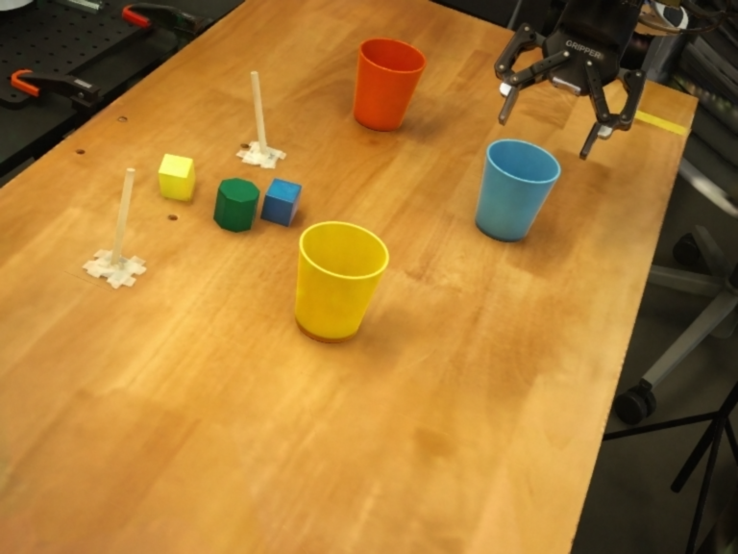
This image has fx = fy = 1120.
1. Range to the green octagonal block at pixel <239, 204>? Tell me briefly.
Looks like 105.8 centimeters.
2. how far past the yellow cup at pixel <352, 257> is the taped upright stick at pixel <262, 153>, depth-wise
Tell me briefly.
19.0 centimeters behind.
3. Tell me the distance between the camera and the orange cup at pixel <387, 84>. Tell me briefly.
Approximately 123.7 centimeters.
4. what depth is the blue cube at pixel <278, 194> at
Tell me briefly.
Maybe 109.1 centimeters.
